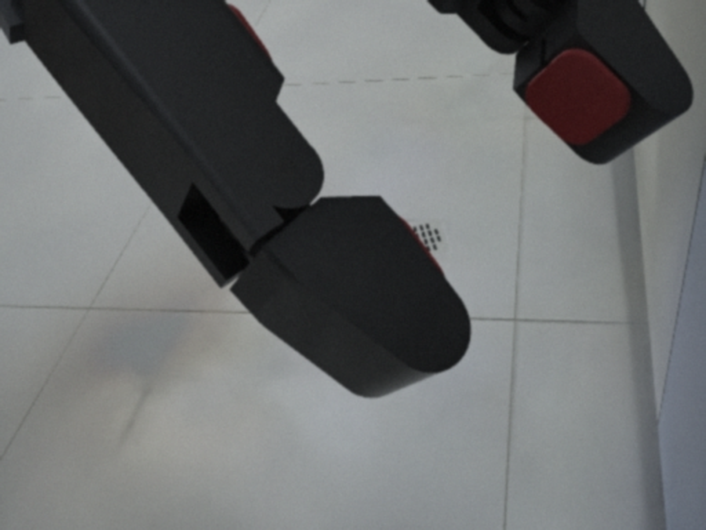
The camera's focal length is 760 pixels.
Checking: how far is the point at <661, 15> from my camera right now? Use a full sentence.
Measured from the camera, the point at <661, 15> is 106.2cm away.
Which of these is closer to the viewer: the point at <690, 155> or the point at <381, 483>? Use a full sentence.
Looking at the point at <690, 155> and the point at <381, 483>, what sits nearer the lens is the point at <690, 155>.
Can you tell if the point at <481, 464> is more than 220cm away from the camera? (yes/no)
no
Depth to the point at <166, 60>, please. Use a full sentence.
The depth of the point at <166, 60> is 18.6cm.
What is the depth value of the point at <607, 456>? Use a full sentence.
Looking through the camera, the point at <607, 456> is about 105.6cm away.
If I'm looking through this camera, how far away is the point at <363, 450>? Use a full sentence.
The point at <363, 450> has a depth from the camera of 112.8cm.
